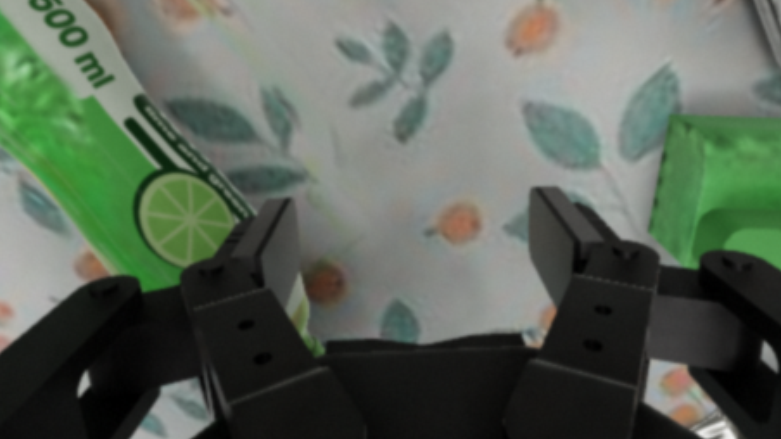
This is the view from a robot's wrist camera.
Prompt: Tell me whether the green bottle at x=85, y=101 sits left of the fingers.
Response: Yep

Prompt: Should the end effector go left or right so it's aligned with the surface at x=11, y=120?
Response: left

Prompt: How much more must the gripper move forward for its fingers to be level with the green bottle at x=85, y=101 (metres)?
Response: 0.060

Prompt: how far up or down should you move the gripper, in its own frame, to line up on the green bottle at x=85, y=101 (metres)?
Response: 0.023 up

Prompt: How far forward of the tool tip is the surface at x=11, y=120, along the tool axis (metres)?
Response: 0.051

